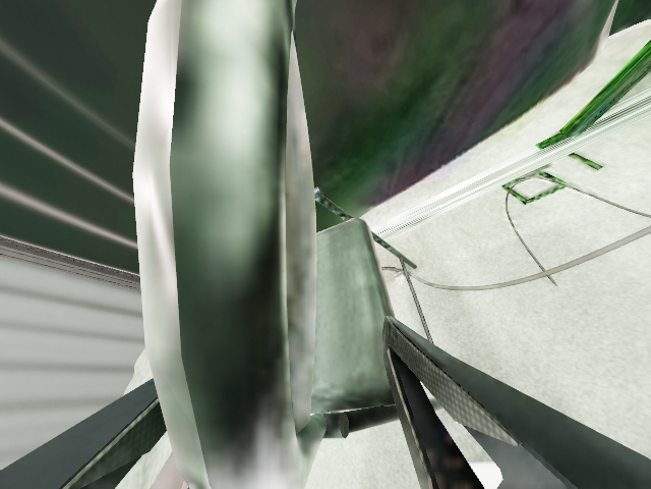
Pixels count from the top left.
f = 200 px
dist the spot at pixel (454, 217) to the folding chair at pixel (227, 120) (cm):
91.4
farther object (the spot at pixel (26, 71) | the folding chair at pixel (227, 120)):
spot at pixel (26, 71)
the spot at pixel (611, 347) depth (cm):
43.9
